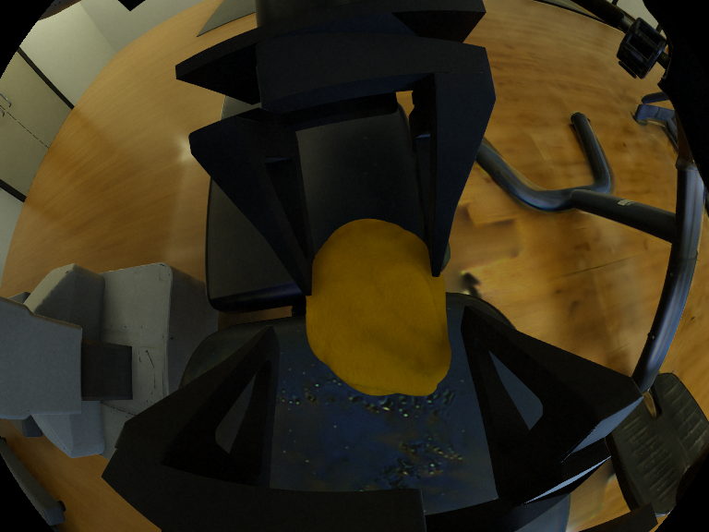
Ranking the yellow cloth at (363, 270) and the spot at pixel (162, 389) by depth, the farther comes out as the spot at pixel (162, 389).
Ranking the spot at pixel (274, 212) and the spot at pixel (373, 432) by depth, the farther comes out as the spot at pixel (373, 432).
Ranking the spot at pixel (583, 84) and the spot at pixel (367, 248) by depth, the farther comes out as the spot at pixel (583, 84).
